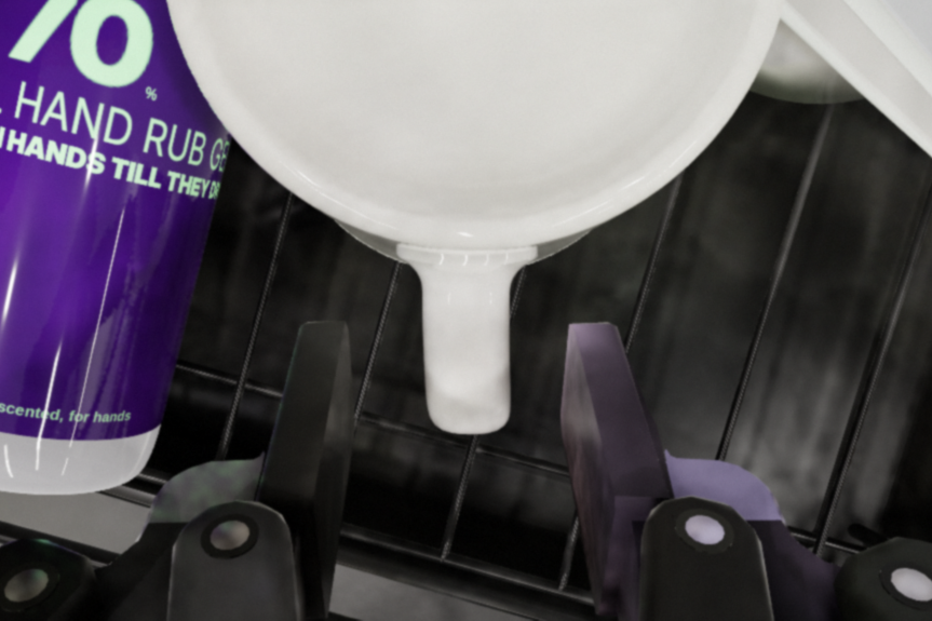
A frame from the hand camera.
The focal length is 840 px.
Question: How far away does the black dish rack at (360, 535) sit from the point where this was shot? A rough figure will do. Write numbers in words.
Answer: seven inches

Question: Is the fingertip distance to the point at (126, 354) shorter than 1 inch? True or false?
Answer: false

Question: On which side, left or right, of the fingers is the black dish rack at (360, 535)?
Answer: left

Question: Distance of the point at (120, 518) from the gripper fingertips? A rough figure will do. Write numbers in words.
Answer: six inches

